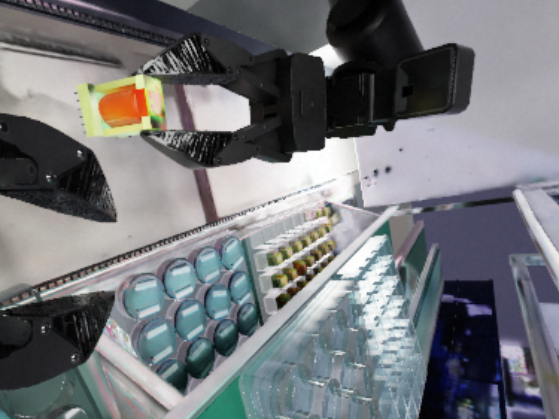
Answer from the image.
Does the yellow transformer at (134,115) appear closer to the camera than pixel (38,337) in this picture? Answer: No
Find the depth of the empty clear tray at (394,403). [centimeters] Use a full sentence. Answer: The camera sees the empty clear tray at (394,403) at a depth of 52.9 cm.
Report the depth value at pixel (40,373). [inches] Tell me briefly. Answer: Measured from the camera, pixel (40,373) is 3.7 in away.
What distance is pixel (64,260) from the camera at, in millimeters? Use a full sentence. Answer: Seen from the camera, pixel (64,260) lies at a depth of 419 mm.
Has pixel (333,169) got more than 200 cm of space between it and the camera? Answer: No
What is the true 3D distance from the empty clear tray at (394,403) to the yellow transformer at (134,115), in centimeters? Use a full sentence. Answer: The 3D distance between the empty clear tray at (394,403) and the yellow transformer at (134,115) comes to 59.0 cm.
